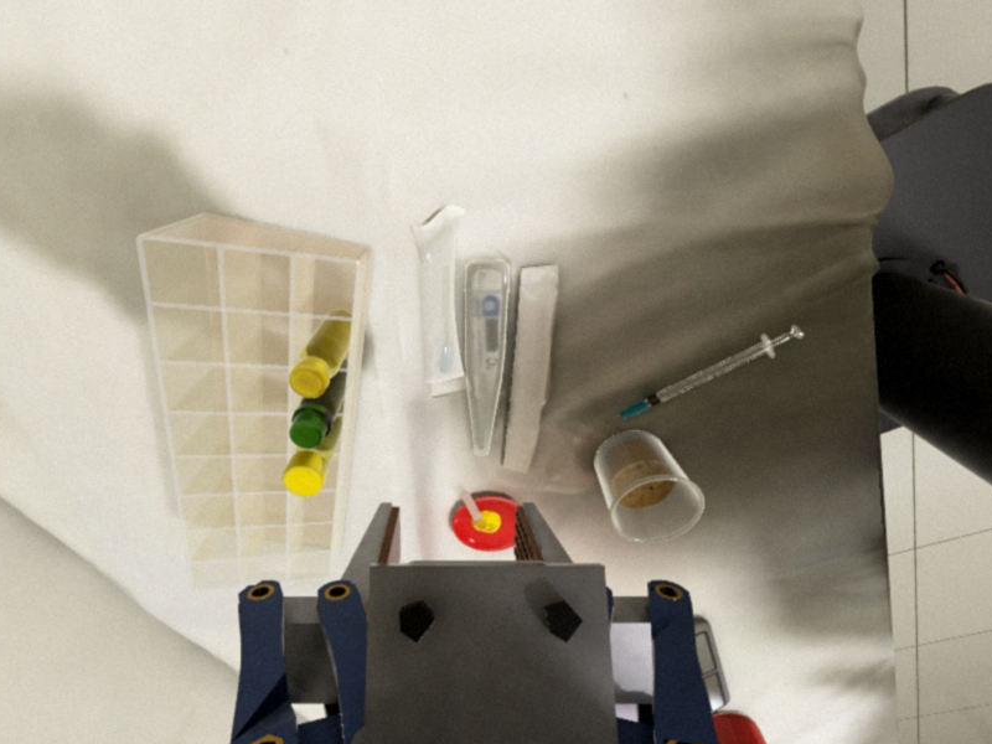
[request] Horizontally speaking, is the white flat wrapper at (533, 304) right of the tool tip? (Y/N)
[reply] Y.
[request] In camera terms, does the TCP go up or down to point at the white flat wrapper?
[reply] up
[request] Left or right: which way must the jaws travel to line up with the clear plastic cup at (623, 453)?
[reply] right
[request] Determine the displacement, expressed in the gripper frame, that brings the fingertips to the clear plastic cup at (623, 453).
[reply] Right by 11.4 cm, down by 1.2 cm, forward by 12.8 cm.
